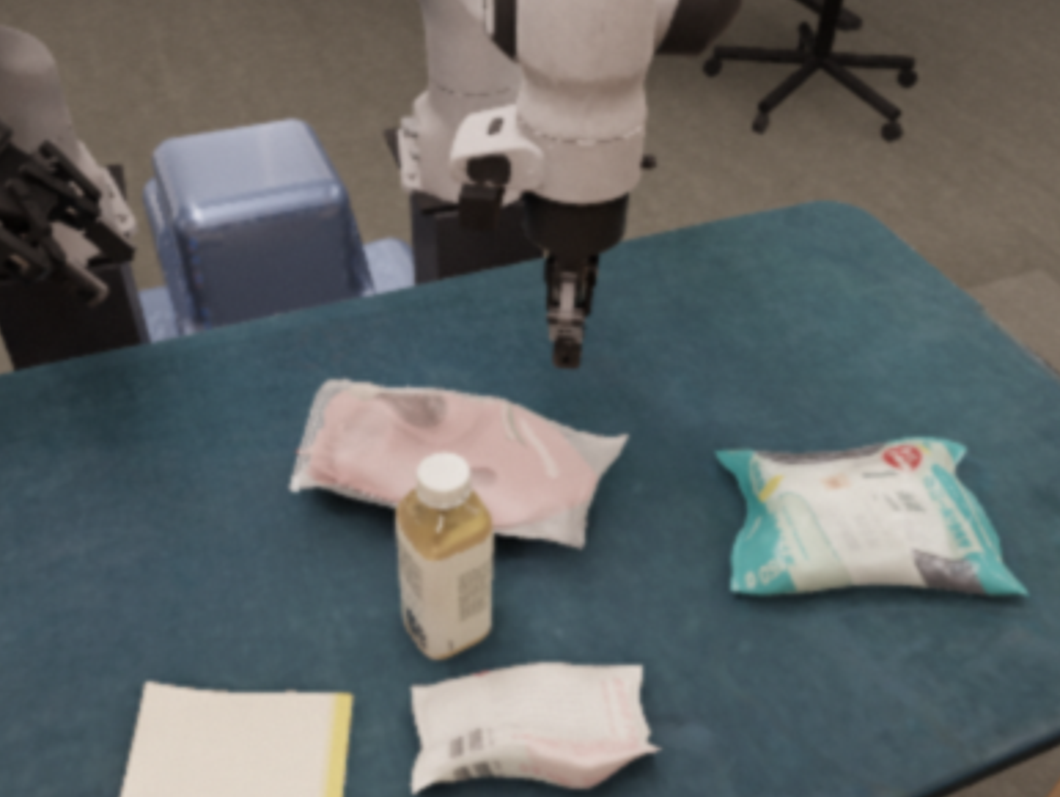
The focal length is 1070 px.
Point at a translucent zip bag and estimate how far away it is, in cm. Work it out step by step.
Location: (512, 471)
Opposite edges: (308, 426), (595, 486)
Span in the image = sqrt((595 - 308)^2 + (486 - 426)^2) = 293 px
True span ≈ 24.1 cm
Depth = focal length * true span / span in the image = 1070 * 24.1 / 293 = 88.0 cm
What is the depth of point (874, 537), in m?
0.874
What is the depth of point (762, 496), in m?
0.925
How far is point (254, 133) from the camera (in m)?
1.351
